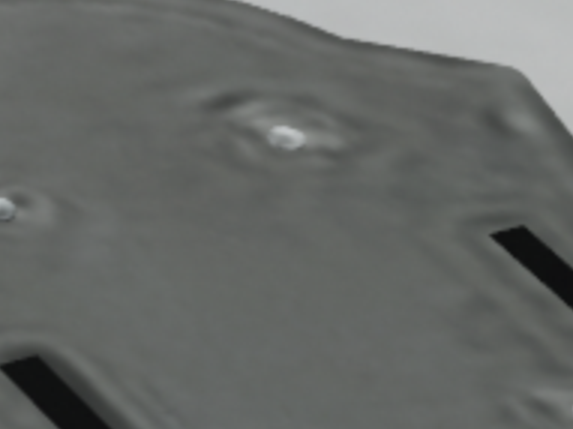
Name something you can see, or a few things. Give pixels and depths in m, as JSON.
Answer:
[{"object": "grey mounting plate", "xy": [373, 337], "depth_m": 0.893}]

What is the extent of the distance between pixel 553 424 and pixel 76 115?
0.122m

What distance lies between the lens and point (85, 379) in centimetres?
86.7

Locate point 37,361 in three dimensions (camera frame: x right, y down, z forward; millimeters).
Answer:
(-45, 26, 869)

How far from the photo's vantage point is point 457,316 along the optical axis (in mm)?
904

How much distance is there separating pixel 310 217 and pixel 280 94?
4.3 cm

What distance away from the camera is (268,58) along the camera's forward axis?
96.9 cm

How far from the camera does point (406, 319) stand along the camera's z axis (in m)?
0.900

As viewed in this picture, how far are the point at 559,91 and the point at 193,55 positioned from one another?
91 millimetres

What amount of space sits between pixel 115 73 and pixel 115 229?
55 millimetres

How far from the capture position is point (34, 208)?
910 millimetres

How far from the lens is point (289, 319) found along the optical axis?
89.4 centimetres

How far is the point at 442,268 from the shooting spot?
36.09 inches

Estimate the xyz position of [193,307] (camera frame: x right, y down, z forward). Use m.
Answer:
(-0.017, 0.017, 0.892)

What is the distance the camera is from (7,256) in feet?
2.938
